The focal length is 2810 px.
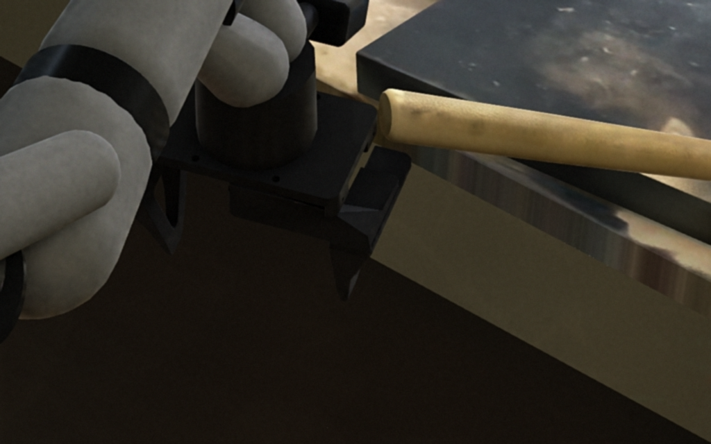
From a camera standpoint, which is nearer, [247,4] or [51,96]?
[51,96]

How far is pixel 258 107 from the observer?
50.34 inches

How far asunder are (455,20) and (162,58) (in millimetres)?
477

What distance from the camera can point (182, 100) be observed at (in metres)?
1.126

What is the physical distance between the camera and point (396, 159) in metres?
1.355

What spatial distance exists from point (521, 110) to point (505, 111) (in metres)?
0.011

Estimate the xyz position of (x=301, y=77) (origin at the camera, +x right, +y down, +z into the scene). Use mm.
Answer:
(-25, -66, 1287)

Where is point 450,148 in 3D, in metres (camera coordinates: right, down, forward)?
(0.046, -0.036, 1.353)

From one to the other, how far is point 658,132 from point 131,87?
39.0 cm

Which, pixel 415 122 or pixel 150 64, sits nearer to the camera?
pixel 150 64

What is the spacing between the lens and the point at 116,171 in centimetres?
105.0

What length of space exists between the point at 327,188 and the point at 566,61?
0.277 meters

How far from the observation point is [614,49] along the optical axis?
1.549 m

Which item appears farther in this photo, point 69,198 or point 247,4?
point 247,4

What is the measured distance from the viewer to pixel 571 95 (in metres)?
1.509

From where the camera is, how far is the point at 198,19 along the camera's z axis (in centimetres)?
113.4

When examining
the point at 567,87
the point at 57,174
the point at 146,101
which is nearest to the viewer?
the point at 57,174

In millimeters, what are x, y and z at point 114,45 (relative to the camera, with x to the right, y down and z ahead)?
(-95, -69, 1100)

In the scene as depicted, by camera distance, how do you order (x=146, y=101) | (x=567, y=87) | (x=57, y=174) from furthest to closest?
(x=567, y=87) → (x=146, y=101) → (x=57, y=174)

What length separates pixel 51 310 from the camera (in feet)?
3.482

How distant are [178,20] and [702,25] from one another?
0.526 m

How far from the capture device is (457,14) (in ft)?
5.147

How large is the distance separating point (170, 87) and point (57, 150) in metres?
0.091
